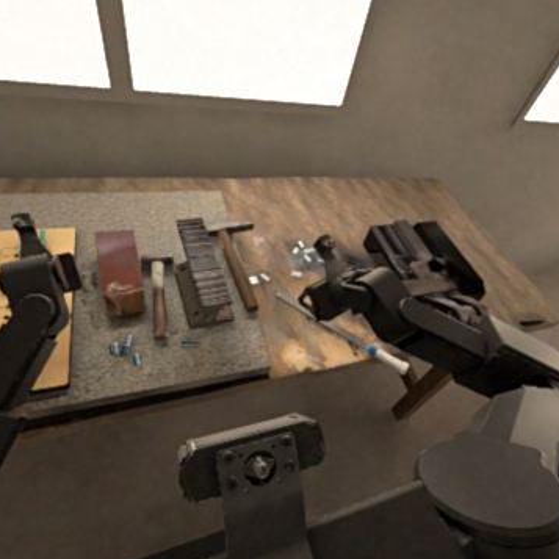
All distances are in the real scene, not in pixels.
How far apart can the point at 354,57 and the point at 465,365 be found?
1018 millimetres

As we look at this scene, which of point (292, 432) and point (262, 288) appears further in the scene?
point (262, 288)

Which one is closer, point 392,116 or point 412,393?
point 392,116

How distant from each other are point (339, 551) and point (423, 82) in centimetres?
144.8

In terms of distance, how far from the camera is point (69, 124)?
111.1 cm

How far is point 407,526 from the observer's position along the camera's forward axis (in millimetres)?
247

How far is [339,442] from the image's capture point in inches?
64.54

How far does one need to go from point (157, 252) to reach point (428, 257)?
69.9 centimetres

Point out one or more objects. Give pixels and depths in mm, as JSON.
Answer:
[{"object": "grey grooved anvil", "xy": [212, 290], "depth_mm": 721}, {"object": "hammer", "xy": [219, 227], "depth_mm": 979}, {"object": "red brown block", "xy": [124, 284], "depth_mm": 759}, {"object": "mallet", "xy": [158, 315], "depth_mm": 773}]

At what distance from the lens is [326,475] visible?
1535 millimetres

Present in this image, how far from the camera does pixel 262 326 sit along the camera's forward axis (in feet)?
2.814

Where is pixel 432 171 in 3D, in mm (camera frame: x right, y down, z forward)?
(697, -469, 1623)

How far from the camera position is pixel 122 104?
1.107 meters

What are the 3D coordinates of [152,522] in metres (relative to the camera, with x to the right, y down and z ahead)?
(-0.460, 0.911, 1.340)

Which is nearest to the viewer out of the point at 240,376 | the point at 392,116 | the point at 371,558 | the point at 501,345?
the point at 371,558

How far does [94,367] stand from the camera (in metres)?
0.700

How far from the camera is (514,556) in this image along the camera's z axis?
24.1cm

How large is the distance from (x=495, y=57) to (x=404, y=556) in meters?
1.587
